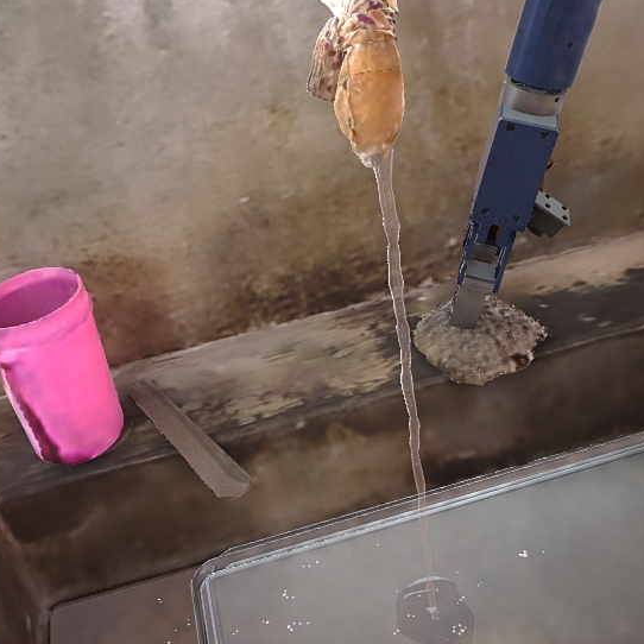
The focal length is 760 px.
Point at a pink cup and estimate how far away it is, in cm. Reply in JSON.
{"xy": [44, 333], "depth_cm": 55.8}
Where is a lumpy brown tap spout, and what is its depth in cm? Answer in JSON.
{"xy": [360, 27], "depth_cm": 36.4}
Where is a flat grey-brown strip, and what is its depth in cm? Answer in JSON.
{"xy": [177, 431], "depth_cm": 63.2}
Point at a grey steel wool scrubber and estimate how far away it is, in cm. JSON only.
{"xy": [488, 358], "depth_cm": 62.0}
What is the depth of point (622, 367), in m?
0.660
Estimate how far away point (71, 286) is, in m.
0.622
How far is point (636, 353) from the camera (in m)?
0.654
